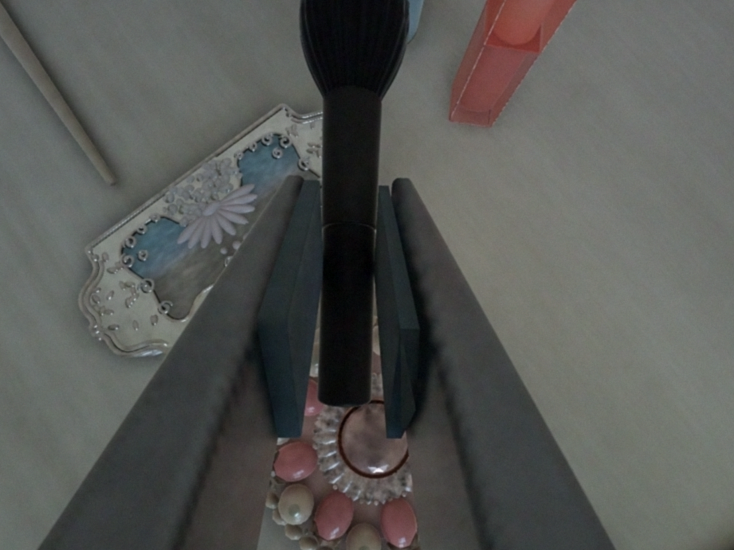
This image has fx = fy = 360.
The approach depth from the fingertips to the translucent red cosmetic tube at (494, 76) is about 0.083 m.
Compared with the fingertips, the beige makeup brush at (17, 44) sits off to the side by 0.143 m left.
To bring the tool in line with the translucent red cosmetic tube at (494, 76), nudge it right.
